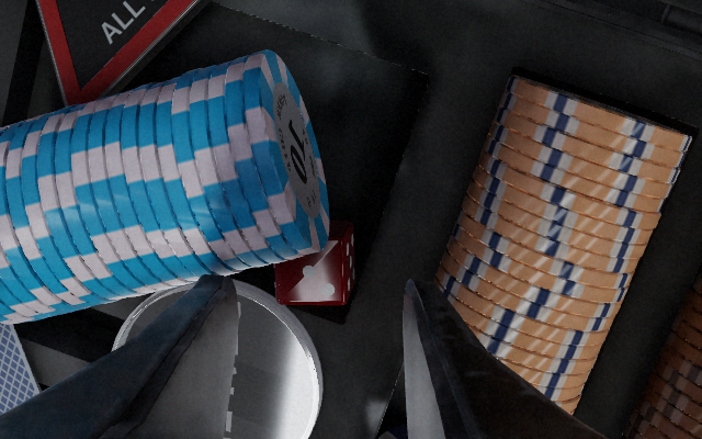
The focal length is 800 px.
The lateral offset of point (116, 154) from the gripper fingertips is 3.6 centimeters left.
Of point (291, 160) and point (666, 325), the manipulator's fingertips sit nearer to point (291, 160).
